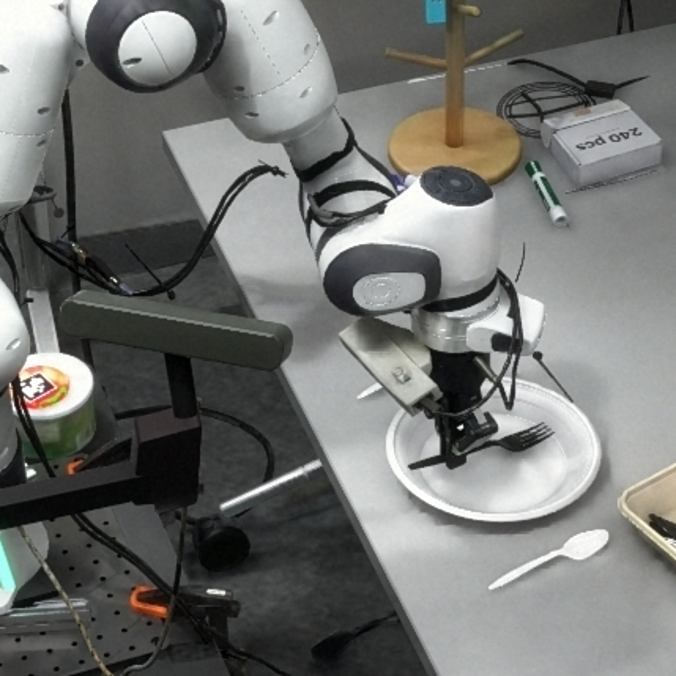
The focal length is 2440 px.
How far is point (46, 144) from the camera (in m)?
2.143
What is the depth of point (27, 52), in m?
2.072
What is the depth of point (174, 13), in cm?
203.6
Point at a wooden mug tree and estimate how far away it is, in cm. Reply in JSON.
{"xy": [487, 148], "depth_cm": 299.9}
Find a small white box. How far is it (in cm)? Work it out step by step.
Pixel: (610, 155)
Endpoints: (551, 156), (649, 127)
Size in the image = sqrt((649 - 551)^2 + (156 - 127)^2) = 102 px
Real size: about 12.4 cm
Distance = focal length * real size / size in the image = 2440 * 12.4 / 102 = 296.6 cm
